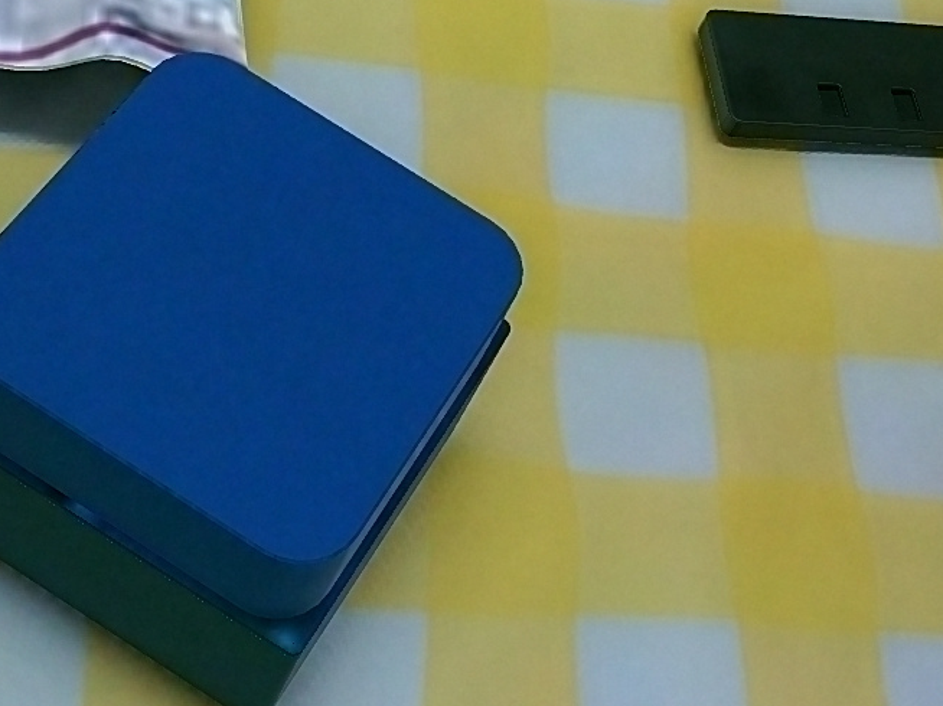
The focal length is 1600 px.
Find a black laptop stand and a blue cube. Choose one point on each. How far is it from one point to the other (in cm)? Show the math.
Black laptop stand: pixel (767, 75), depth ≈ 32.1 cm
Blue cube: pixel (261, 260), depth ≈ 21.2 cm
Offset across the image ≈ 9.9 cm
Depth offset = 32.1 - 21.2 = 10.9 cm
Straight-line distance = sqrt(offset across the image^2 + depth offset^2) = sqrt(9.9^2 + 10.9^2) = 14.7 cm
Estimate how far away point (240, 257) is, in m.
0.211
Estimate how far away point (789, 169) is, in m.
0.321
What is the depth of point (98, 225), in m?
0.209
